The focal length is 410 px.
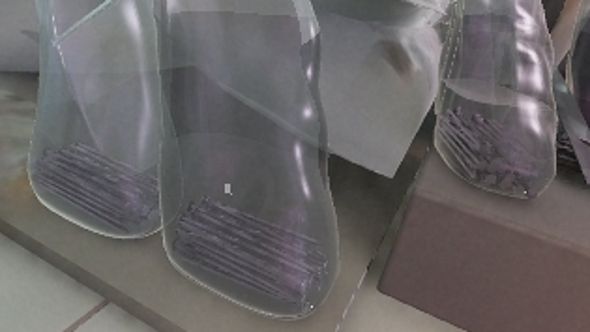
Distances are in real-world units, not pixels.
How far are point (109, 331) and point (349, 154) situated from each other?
143mm

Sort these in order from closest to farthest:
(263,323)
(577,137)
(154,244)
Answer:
(263,323), (154,244), (577,137)

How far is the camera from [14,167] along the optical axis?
26.3cm

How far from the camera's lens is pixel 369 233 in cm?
27.8

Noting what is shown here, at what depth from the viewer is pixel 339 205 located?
0.997ft

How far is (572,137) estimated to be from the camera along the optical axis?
25.9 cm

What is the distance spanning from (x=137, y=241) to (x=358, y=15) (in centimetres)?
20.1

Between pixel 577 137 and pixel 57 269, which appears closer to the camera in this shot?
pixel 57 269

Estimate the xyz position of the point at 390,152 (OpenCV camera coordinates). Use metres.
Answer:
(0.055, -0.008, 0.235)

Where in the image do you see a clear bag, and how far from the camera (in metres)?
(79, 72), 0.199 metres

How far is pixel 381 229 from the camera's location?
28.5 cm

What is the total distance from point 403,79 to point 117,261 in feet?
0.681

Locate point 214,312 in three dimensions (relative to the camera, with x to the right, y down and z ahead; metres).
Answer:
(-0.038, 0.068, 0.191)

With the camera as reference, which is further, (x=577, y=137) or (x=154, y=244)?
(x=577, y=137)

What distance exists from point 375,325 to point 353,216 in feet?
0.293

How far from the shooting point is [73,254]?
20.5 centimetres

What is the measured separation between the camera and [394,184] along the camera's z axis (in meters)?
0.355

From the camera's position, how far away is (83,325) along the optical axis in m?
0.182
